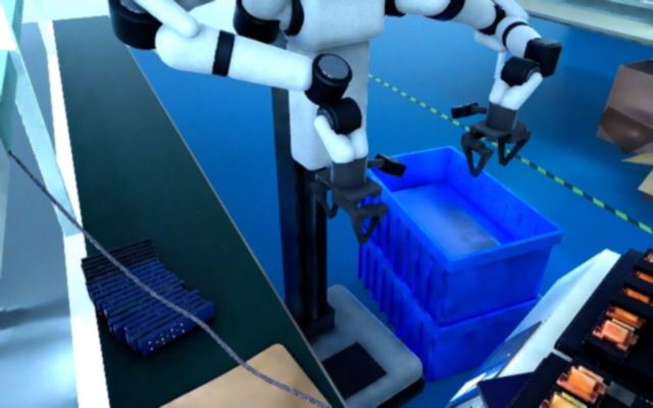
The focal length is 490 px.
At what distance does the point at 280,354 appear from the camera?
884mm

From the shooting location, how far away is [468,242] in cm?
169.1

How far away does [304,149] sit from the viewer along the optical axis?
1.09 meters

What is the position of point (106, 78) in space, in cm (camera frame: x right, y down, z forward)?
(-101.0, -57.9, 223.7)

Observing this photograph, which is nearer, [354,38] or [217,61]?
[217,61]

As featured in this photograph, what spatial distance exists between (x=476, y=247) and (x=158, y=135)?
1174 millimetres

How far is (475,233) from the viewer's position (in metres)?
1.74

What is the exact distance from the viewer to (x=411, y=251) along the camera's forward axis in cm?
162.1

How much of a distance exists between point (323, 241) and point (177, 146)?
62.4 centimetres

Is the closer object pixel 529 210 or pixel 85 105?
pixel 529 210

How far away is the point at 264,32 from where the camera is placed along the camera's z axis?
91.2 cm

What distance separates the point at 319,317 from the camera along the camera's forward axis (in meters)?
1.57

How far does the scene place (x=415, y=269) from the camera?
1593mm

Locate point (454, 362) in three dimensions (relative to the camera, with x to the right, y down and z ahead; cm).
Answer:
(44.1, 54.7, 167.7)

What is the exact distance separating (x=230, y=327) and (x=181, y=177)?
0.64m

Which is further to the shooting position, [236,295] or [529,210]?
[529,210]

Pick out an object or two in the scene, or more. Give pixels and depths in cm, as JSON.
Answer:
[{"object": "dark blue slab", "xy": [156, 343], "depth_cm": 90.5}, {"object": "bendy cable", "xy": [83, 232], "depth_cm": 58.1}, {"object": "blue crate", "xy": [398, 236], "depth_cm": 169.2}]

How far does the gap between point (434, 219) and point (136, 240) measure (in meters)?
1.06
